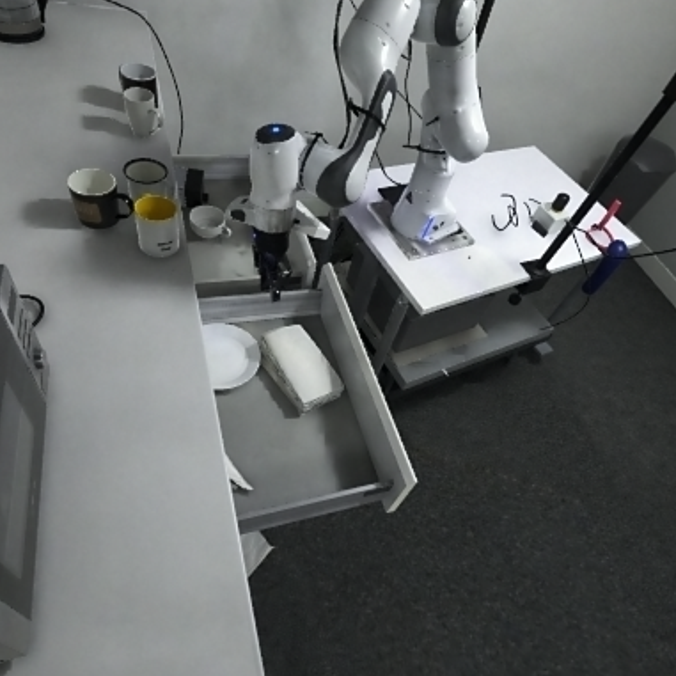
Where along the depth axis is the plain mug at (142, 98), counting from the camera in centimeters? Roughly 131.3 centimetres.
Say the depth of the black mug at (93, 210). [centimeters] Roughly 106.1 centimetres.
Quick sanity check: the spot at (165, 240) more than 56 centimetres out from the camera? Yes.
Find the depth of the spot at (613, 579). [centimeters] Roughly 176.2 centimetres.
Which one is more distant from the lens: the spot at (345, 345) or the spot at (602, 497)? The spot at (602, 497).
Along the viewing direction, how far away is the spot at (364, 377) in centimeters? Roughly 108.6 centimetres.
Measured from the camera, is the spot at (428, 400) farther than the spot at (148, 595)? Yes.
